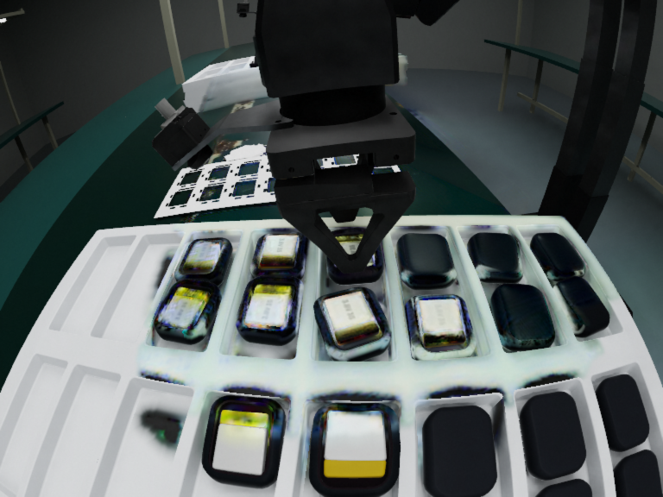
Q1. What's the distance from my viewpoint to the black casing located at [350, 314]? No need to be exact.
A1. ~19 cm

Q2. Give the depth of the plain black casings located at [449, 439] relative to the camera. No need to be exact.
A2. ~13 cm

Q3. how far the plain black casings located at [449, 439] from the black casing located at [350, 314]
No need to be exact.
A3. ~9 cm

Q4. Range to the spot at pixel [142, 396]? No need to be exact.
A4. ~16 cm

